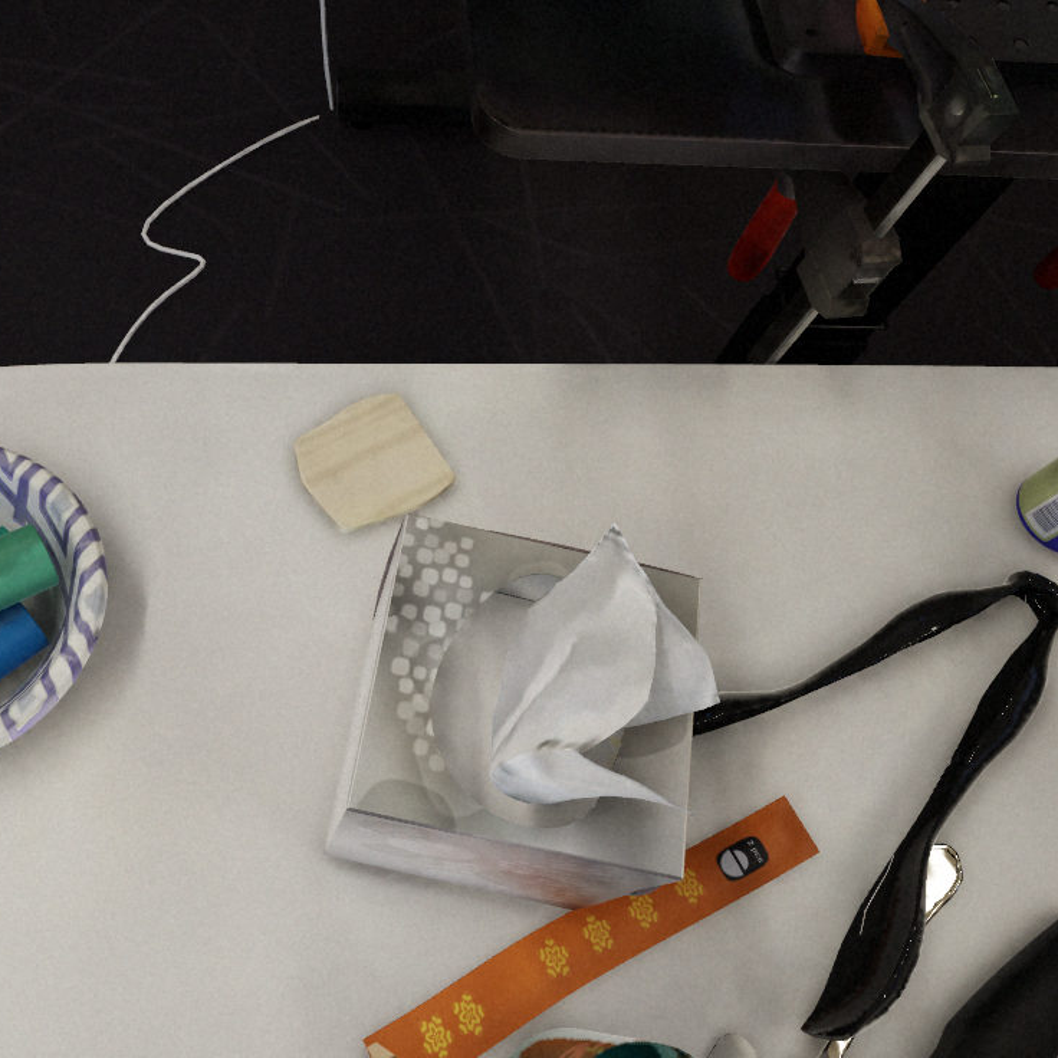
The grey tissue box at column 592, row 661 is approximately 0.12 metres in width.
